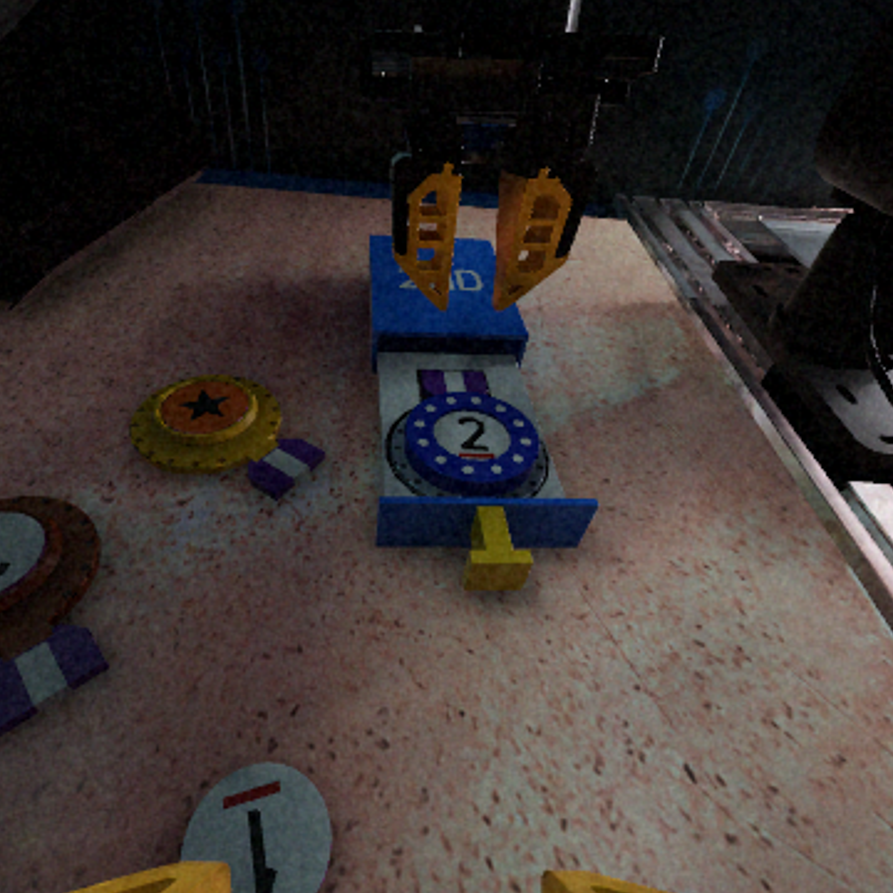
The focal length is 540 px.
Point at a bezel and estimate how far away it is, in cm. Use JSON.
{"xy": [517, 465], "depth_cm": 22.9}
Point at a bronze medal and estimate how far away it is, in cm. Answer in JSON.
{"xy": [28, 651], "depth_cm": 17.8}
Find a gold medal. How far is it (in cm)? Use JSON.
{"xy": [279, 479], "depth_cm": 23.9}
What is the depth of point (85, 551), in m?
0.206
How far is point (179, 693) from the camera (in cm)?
17.6
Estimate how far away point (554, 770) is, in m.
0.167
